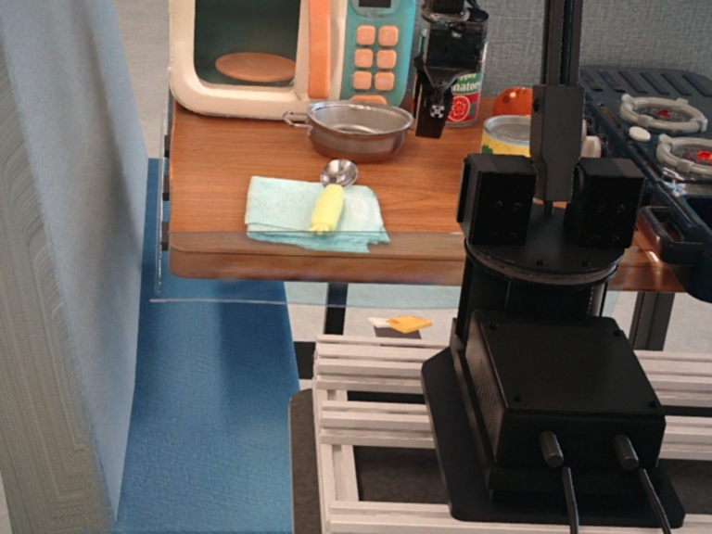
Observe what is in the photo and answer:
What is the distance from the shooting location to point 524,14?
1.398m

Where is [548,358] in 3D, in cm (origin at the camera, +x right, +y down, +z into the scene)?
(10.8, 5.1, 75.8)

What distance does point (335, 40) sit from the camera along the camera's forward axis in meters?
1.272

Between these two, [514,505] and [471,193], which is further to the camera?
[471,193]

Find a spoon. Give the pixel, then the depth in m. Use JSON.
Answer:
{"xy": [320, 220], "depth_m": 1.041}

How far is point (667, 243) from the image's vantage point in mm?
1008

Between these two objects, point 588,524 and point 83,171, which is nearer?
point 588,524

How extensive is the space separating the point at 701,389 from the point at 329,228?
1.014 feet

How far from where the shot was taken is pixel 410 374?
0.881 m

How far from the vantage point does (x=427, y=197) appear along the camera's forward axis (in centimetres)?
115.8

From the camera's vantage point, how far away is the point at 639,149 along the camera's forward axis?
118.1cm

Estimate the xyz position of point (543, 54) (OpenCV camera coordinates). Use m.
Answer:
(0.113, -0.128, 0.810)

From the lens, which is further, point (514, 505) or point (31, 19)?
point (31, 19)

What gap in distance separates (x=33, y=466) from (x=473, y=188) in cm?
41.4

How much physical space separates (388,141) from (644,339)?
489mm

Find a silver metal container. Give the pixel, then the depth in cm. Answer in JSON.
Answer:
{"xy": [338, 136], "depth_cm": 120.1}

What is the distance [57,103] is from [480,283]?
0.404m

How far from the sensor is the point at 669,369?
909mm

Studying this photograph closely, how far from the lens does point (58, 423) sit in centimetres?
98.2
